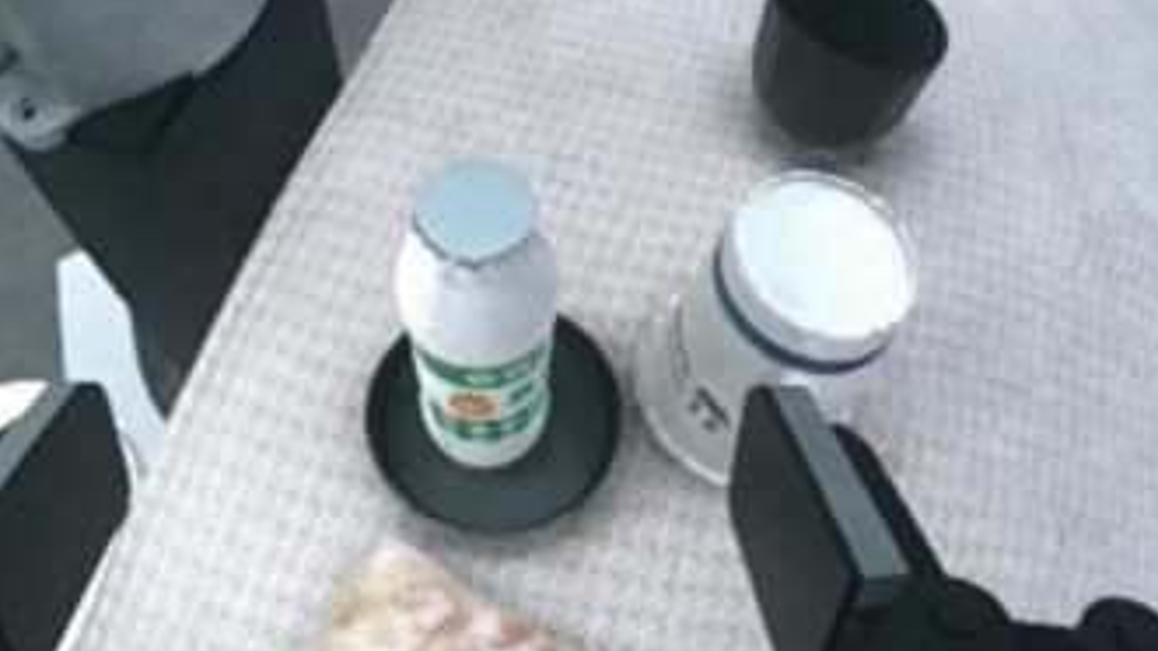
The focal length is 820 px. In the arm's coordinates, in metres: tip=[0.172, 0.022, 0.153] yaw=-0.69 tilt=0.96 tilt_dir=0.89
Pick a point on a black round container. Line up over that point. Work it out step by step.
Black round container: at (834, 43)
Going straight down, the gripper lands at: (465, 587)
Error right in the image ≈ 0.160 m
Error up in the image ≈ 0.227 m
Image right, in the arm's axes = (cos(yaw), sin(yaw)) = (cos(-0.69), sin(-0.69)) = (0.771, -0.637)
Image up, in the arm's axes = (-sin(yaw), cos(yaw)) = (0.637, 0.771)
Move = error right × image right + error up × image up = 0.160 × (0.771, -0.637) + 0.227 × (0.637, 0.771) = (0.268, 0.073) m
Goal = tip + move = (0.172, 0.022) + (0.268, 0.073) = (0.440, 0.095) m
Distance to move = √(0.268² + 0.073²) = 0.278 m
Lined up to begin with (within 0.02 m)? 0.278 ≥ 0.02, so no
